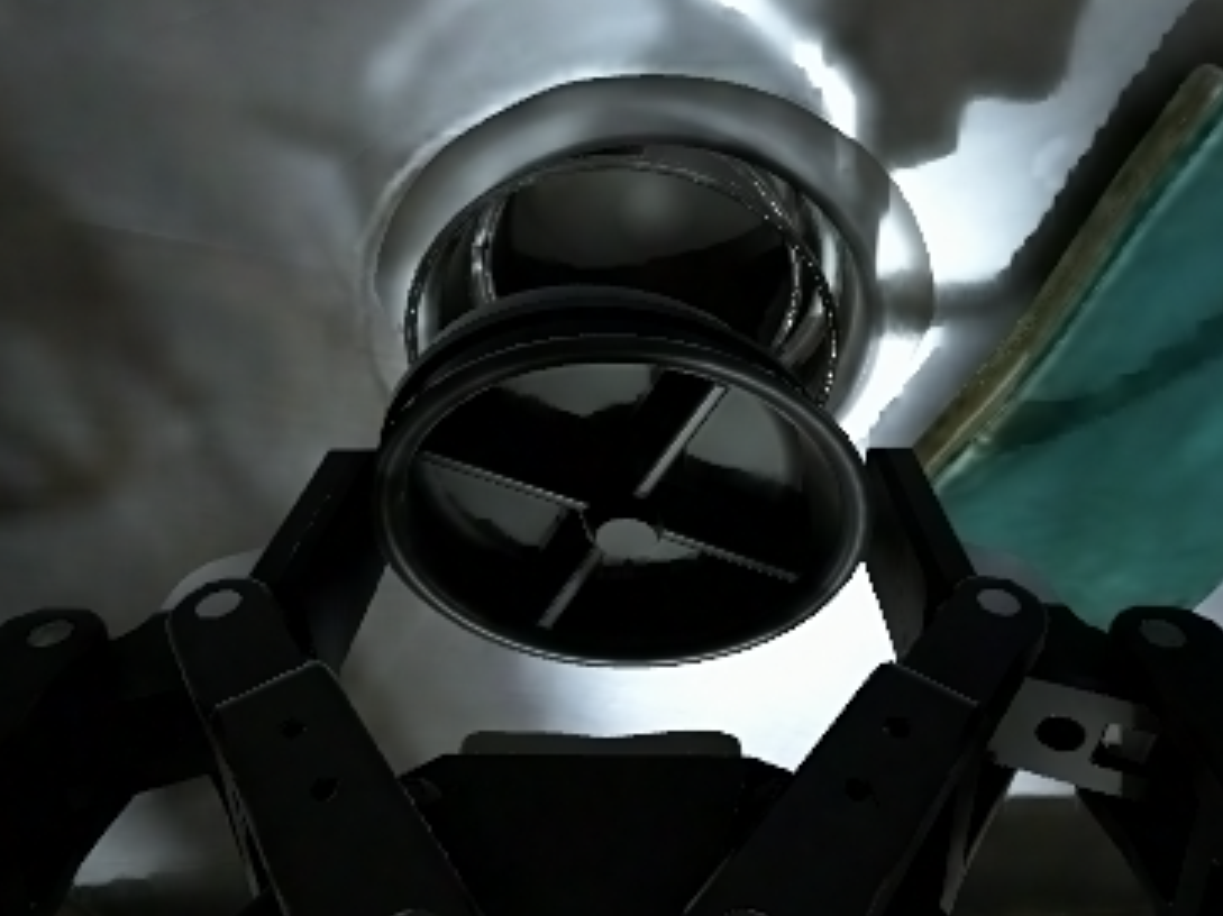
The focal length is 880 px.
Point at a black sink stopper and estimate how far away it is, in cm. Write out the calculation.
Location: (550, 489)
Endpoints: (380, 421), (868, 543)
Span in pixels = sqrt((868 - 380)^2 + (543 - 421)^2) = 503 px
Actual span ≈ 8.1 cm
Depth = focal length * actual span / span in pixels = 880 * 8.1 / 503 = 14.2 cm
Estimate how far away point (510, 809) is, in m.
0.087
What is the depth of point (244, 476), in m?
0.210
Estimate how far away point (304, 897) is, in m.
0.071
